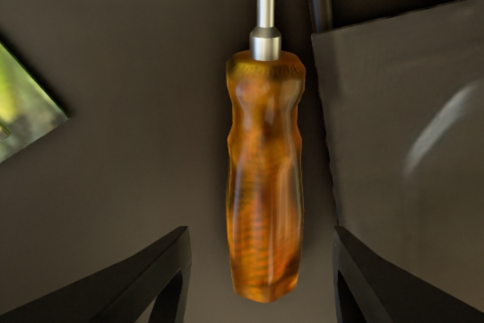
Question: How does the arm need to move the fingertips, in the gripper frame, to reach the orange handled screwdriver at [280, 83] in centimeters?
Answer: Right: 0.6cm, up: 4.4cm and forward: 2.8cm.

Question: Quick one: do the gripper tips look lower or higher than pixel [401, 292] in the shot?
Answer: Higher.

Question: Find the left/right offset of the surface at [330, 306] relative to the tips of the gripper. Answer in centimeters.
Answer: Right: 3.2cm.

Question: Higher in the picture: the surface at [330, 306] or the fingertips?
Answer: The fingertips.

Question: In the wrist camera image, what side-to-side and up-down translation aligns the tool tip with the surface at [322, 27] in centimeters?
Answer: Right: 2.1cm and up: 5.7cm.

